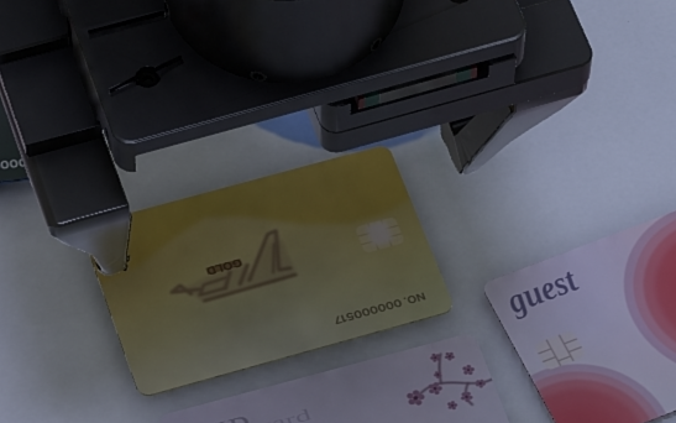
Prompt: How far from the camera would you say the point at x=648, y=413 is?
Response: 38.5 inches

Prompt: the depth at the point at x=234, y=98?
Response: 34.5 inches

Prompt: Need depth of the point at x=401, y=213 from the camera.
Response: 39.7 inches

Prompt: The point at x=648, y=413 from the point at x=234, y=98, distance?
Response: 6.5 inches

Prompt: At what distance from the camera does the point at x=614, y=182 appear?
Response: 40.1 inches

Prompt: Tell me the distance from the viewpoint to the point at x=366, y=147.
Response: 40.3 inches

